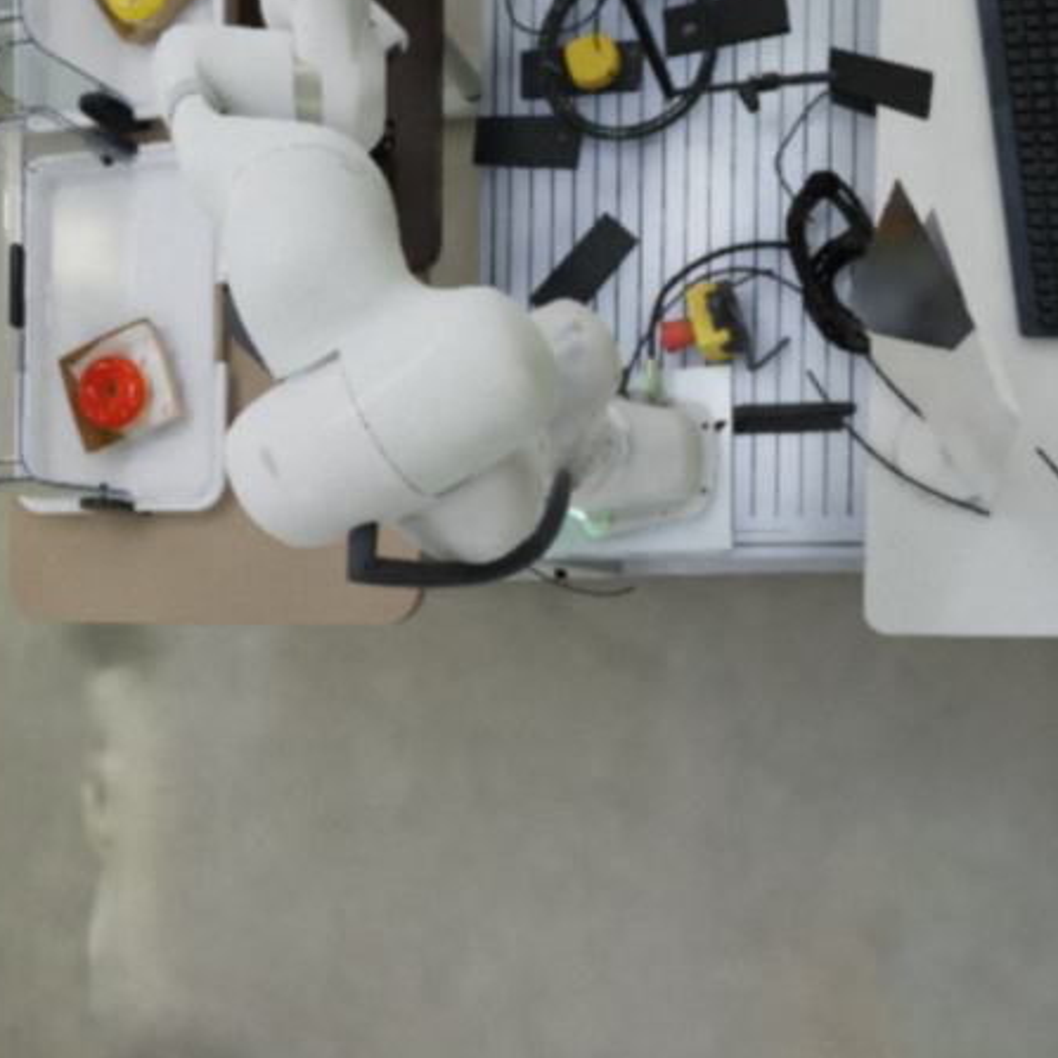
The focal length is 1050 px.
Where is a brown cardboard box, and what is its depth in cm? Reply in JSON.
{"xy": [93, 439], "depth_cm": 133.7}
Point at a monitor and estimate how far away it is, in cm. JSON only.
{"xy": [936, 323], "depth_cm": 78.7}
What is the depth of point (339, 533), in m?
0.679
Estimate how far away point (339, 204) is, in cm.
63.3
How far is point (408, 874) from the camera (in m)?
2.241
